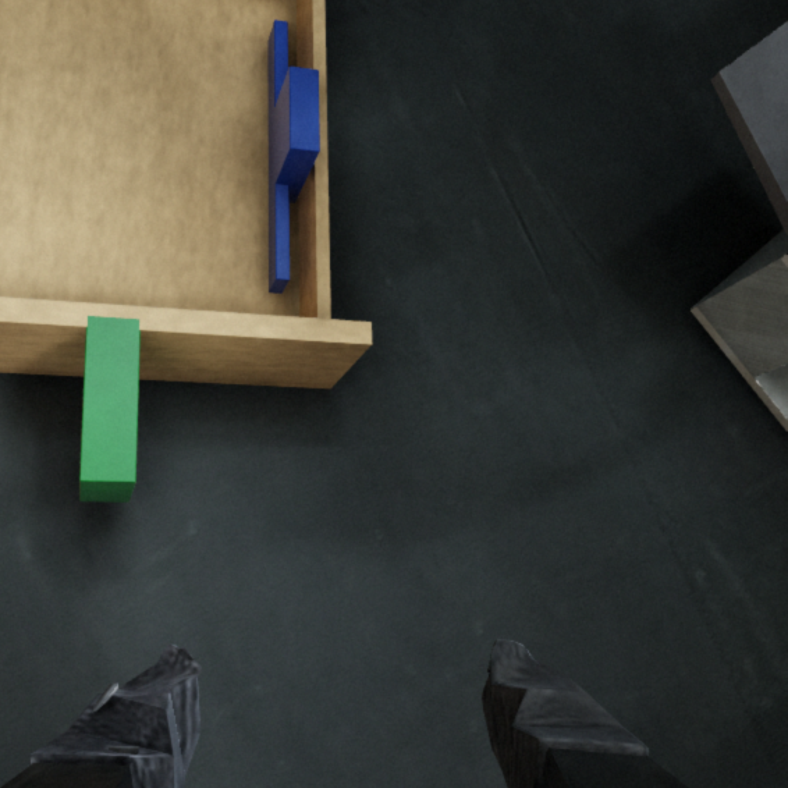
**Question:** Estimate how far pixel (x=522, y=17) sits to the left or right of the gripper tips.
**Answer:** right 5.9 centimeters

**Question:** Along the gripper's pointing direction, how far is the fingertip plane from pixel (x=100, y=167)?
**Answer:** 16.1 centimeters

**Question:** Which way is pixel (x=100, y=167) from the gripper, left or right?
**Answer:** left

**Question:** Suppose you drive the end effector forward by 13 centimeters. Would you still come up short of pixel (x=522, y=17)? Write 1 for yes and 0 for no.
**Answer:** 1

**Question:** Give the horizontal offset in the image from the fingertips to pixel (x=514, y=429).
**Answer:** right 5.0 centimeters

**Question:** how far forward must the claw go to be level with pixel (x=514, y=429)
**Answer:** 13.6 centimeters

